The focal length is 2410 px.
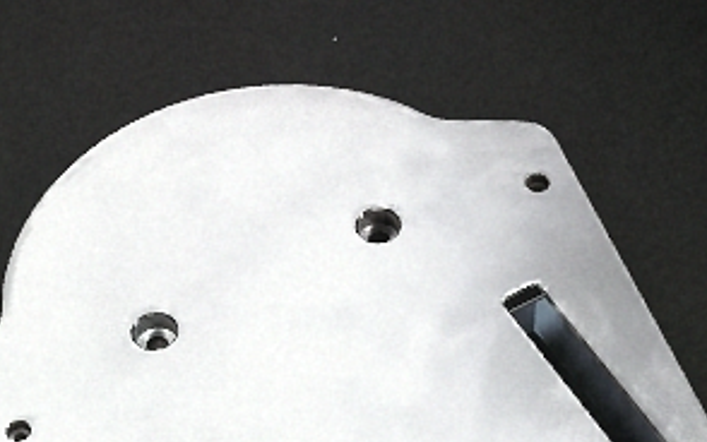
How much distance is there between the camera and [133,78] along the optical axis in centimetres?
74.0

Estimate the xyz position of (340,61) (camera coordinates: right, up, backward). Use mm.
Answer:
(-4, 49, -741)

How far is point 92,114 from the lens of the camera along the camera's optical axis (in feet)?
2.398

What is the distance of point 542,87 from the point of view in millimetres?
731

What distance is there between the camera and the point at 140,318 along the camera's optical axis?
654 millimetres

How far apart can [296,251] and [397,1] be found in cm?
12.2

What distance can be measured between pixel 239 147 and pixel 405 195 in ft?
0.168

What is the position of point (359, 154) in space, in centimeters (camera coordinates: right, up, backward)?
(0.2, 1.9, -68.8)

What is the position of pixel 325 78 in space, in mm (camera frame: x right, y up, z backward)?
(-8, 44, -737)

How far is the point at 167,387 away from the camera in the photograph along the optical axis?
2.095 ft

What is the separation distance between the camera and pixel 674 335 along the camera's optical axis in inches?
26.37

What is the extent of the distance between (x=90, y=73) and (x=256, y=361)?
14.1cm

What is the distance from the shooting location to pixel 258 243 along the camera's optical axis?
2.193 feet

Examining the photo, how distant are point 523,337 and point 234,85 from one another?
5.62 inches

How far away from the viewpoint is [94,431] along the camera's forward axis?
630 mm

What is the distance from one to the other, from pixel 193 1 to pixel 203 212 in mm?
107

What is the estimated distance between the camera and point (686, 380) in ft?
2.078

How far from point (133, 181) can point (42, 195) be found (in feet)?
0.130
